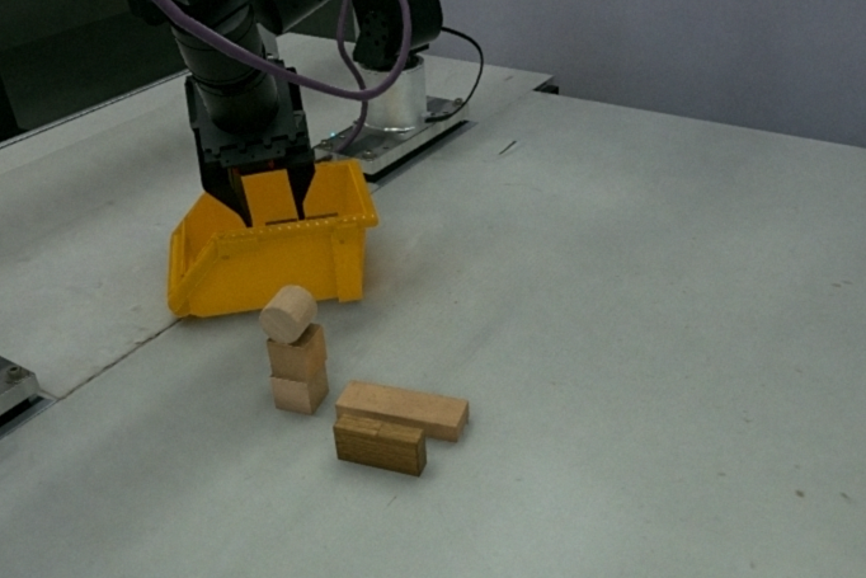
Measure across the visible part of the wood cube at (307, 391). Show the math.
Physical span ≈ 4.0 cm
Endpoints: (274, 399), (328, 386)
Span in pixels = sqrt((328 - 274)^2 + (399 - 386)^2) = 56 px
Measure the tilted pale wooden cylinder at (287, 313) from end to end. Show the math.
Physical span ≈ 4.1 cm
Endpoints: (269, 337), (306, 291)
Span in pixels = sqrt((306 - 269)^2 + (337 - 291)^2) = 59 px
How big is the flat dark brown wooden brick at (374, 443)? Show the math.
Physical span ≈ 6.3 cm
Endpoints: (334, 435), (426, 454)
Span in pixels = sqrt((426 - 334)^2 + (454 - 435)^2) = 94 px
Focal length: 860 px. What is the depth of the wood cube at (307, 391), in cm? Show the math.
Distance from the camera = focal length * physical span / span in pixels = 860 * 4.0 / 56 = 61.4 cm
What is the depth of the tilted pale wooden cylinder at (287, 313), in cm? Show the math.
Distance from the camera = focal length * physical span / span in pixels = 860 * 4.1 / 59 = 59.8 cm
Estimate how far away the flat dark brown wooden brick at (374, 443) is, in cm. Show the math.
Distance from the camera = focal length * physical span / span in pixels = 860 * 6.3 / 94 = 57.6 cm
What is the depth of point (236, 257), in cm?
70.2
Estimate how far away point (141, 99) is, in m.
1.171
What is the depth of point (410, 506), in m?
0.546
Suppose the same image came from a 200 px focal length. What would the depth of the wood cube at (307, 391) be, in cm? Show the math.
Distance from the camera = focal length * physical span / span in pixels = 200 * 4.0 / 56 = 14.3 cm
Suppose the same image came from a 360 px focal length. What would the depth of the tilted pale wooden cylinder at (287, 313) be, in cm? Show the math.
Distance from the camera = focal length * physical span / span in pixels = 360 * 4.1 / 59 = 25.0 cm
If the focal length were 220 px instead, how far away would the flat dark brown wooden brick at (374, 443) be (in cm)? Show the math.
Distance from the camera = focal length * physical span / span in pixels = 220 * 6.3 / 94 = 14.7 cm
